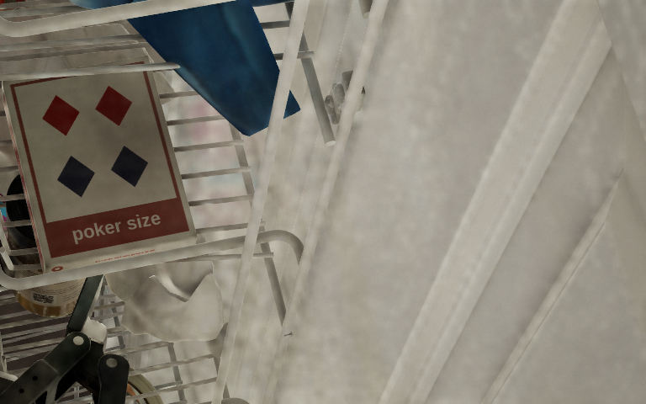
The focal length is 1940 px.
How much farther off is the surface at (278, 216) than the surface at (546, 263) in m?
~0.36 m

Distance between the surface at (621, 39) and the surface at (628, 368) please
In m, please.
~0.08 m

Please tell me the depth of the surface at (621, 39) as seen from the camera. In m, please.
~0.41 m

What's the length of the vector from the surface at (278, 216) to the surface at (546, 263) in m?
~0.37 m

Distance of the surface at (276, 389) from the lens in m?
~0.91 m

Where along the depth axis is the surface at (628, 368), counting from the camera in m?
~0.45 m

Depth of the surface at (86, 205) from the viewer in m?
~0.82 m

